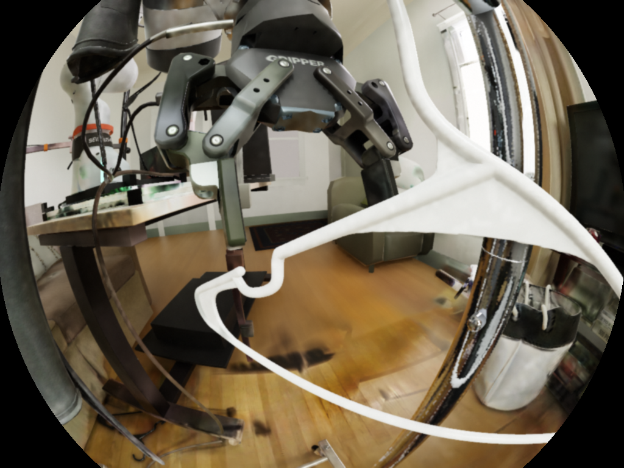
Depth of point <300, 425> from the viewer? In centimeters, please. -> 53.8
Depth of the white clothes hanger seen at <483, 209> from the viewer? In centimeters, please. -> 4.9
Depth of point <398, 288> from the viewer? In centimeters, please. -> 143.2
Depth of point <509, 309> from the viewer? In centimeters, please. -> 6.3
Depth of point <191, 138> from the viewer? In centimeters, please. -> 7.5
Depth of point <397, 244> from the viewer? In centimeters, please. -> 163.1
